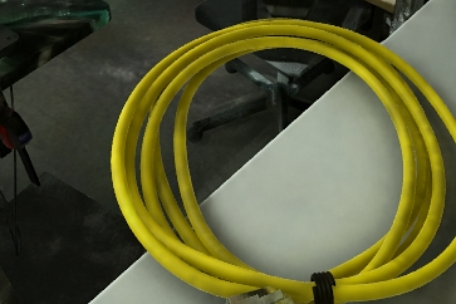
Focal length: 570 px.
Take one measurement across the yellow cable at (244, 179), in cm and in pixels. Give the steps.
Physical span: about 15.1 cm
Edge pixels: (123, 213), (455, 121)
Span in pixels = sqrt((455 - 123)^2 + (213 - 121)^2) = 345 px
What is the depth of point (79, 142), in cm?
201.3
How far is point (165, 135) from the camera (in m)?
2.058
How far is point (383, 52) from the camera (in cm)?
28.9
